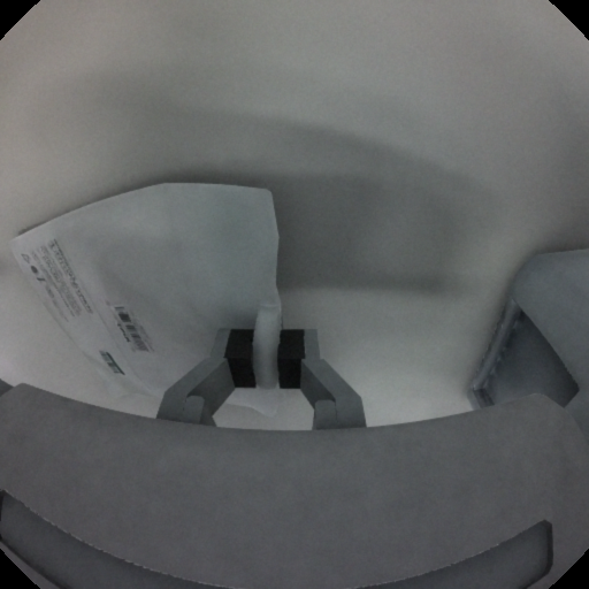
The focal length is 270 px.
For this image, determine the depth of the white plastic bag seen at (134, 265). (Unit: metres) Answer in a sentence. The range from the camera to the white plastic bag seen at (134, 265) is 0.106 meters.
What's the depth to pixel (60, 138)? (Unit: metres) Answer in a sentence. Pixel (60, 138) lies at roughly 0.081 meters from the camera.
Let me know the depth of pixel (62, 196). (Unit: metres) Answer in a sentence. The camera sees pixel (62, 196) at a depth of 0.099 meters.
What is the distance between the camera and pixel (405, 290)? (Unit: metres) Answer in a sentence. From where the picture was taken, pixel (405, 290) is about 0.136 meters away.
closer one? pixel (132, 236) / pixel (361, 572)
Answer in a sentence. When pixel (132, 236) and pixel (361, 572) are compared by distance to the camera, the closer is pixel (361, 572).
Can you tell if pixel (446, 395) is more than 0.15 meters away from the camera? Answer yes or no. yes
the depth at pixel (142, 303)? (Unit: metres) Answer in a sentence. From where the picture was taken, pixel (142, 303) is about 0.114 meters away.
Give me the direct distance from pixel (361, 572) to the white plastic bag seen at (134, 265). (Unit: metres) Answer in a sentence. The distance separating pixel (361, 572) and the white plastic bag seen at (134, 265) is roughly 0.132 meters.
